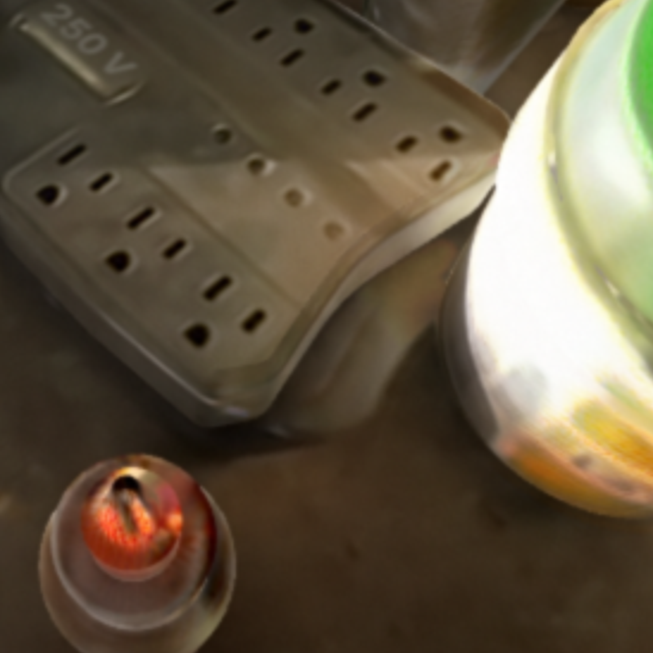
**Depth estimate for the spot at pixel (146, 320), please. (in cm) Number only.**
17.5

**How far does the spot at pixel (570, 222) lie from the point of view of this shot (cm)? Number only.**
14.1

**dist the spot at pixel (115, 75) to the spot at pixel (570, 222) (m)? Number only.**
0.130

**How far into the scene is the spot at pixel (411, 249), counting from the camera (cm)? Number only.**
23.1

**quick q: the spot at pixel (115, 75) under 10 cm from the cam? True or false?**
false

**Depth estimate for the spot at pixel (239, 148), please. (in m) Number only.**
0.202

